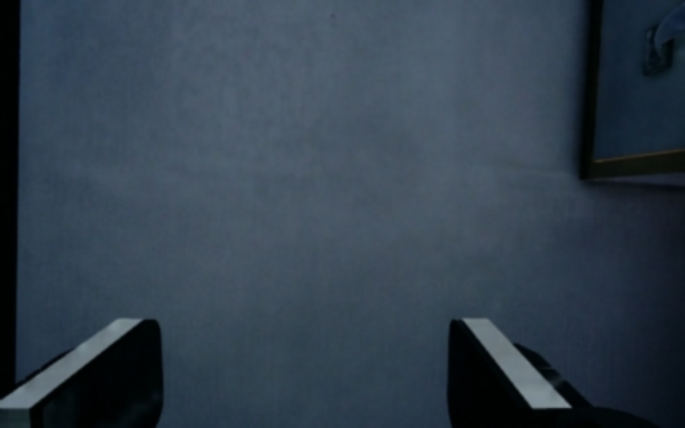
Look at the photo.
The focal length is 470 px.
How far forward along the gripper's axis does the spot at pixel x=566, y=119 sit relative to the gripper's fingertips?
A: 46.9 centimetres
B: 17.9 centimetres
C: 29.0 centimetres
C
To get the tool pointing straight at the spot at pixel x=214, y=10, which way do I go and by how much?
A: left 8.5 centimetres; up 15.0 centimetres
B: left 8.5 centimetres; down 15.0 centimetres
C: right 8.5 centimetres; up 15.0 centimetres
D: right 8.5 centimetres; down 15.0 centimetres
A
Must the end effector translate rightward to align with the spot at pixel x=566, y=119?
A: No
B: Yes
B
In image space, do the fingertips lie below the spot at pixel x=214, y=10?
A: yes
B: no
A
